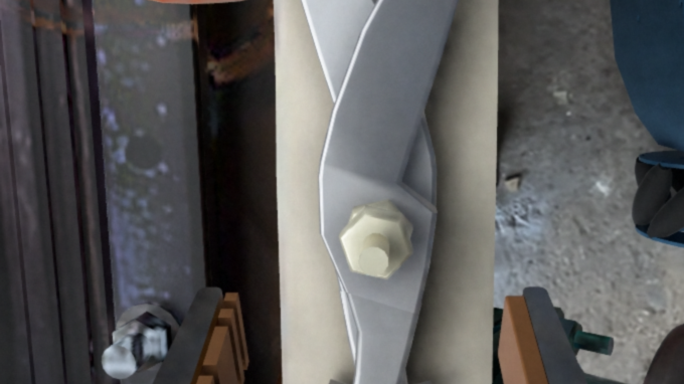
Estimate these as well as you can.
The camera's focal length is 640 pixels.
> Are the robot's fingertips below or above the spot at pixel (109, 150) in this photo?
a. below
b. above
a
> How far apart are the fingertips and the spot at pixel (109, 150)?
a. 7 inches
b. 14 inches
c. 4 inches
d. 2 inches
a
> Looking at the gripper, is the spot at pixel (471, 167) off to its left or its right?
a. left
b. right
b
